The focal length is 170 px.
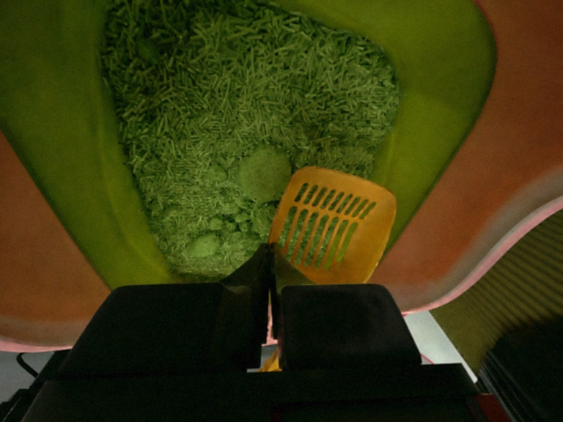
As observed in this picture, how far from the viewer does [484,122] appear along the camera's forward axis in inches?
4.14

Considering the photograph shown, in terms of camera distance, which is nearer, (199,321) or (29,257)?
(199,321)

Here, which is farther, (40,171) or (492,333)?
(492,333)

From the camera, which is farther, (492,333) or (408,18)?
(492,333)

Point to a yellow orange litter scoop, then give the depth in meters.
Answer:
(359,251), 0.172 meters

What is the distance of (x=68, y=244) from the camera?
11.1cm

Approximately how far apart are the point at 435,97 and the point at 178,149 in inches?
8.15

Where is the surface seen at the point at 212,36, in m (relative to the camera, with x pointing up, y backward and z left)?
(0.106, -0.103, 0.042)

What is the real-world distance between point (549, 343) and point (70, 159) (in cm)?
31.1

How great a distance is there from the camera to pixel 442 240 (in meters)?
0.13

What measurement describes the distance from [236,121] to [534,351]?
253 mm

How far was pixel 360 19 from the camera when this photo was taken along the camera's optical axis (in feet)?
0.37

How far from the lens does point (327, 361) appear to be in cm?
2.5

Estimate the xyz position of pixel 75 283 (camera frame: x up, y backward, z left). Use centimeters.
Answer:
(-4.9, -11.4, 13.8)

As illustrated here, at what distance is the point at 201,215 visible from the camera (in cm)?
19.1

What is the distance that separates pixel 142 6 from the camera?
0.10 m

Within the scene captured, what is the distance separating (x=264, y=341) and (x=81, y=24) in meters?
0.21

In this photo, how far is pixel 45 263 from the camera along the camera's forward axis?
0.10 m
